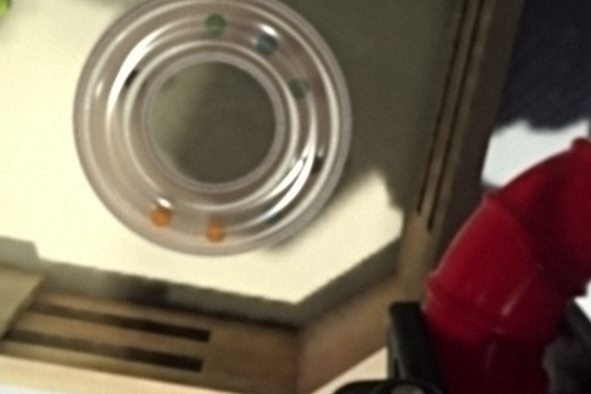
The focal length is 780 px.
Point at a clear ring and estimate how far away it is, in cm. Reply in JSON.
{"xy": [130, 64], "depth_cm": 22.9}
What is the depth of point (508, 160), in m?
0.266
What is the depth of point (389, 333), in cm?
15.6
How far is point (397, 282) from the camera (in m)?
0.255
